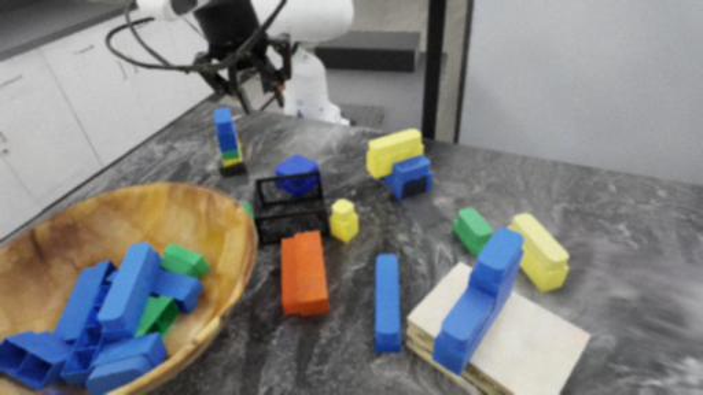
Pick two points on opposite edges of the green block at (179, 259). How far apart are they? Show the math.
True span: about 6.8 cm
Opposite edges: (163, 255), (209, 267)
Span in pixels = sqrt((209 - 163)^2 + (267 - 255)^2) = 48 px
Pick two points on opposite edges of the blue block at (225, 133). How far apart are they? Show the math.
True span: about 8.0 cm
Opposite edges: (221, 108), (229, 150)
Span in pixels = sqrt((229 - 221)^2 + (150 - 108)^2) = 43 px
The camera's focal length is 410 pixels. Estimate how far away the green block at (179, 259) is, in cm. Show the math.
Depth = focal length * true span / span in pixels = 410 * 6.8 / 48 = 58.1 cm
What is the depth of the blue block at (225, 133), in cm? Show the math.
Depth = focal length * true span / span in pixels = 410 * 8.0 / 43 = 76.3 cm
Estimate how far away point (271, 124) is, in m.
0.952
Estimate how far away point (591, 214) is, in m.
0.666
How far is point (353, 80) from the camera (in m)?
1.507
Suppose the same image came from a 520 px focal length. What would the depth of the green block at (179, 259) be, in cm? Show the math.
Depth = focal length * true span / span in pixels = 520 * 6.8 / 48 = 73.7 cm
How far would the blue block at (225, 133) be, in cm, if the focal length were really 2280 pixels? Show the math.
Depth = focal length * true span / span in pixels = 2280 * 8.0 / 43 = 424.2 cm
